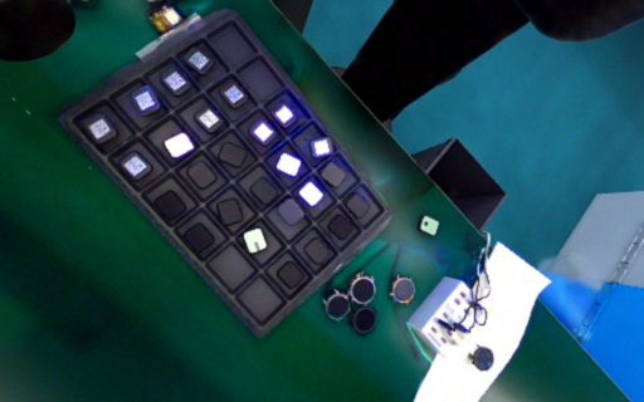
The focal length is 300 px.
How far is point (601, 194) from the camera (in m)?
1.764
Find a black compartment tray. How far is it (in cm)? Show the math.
Pixel: (267, 293)
Opposite edges: (139, 57), (332, 276)
Span in pixels = sqrt((332 - 139)^2 + (276 - 57)^2) = 292 px
True span ≈ 49.5 cm
Depth = focal length * true span / span in pixels = 300 * 49.5 / 292 = 50.9 cm
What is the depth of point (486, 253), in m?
0.655
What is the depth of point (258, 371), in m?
0.528
